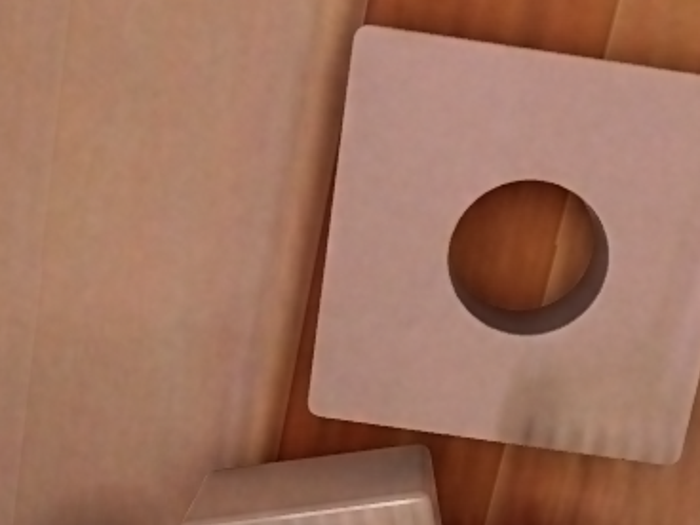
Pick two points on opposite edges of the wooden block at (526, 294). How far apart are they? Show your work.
Physical size ≈ 4.4 cm
Endpoints: (505, 443), (561, 53)
Size in the image = √((561 - 505)² + (443 - 53)²) = 394 px
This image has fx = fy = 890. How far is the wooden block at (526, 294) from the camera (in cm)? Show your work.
Distance = focal length × physical size / size in the image = 890 × 4.4 / 394 = 9.9 cm
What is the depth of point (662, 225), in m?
0.10
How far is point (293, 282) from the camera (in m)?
0.11
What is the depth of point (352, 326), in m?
0.10
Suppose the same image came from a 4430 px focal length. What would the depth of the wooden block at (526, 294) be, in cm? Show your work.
Distance = focal length × physical size / size in the image = 4430 × 4.4 / 394 = 49.5 cm
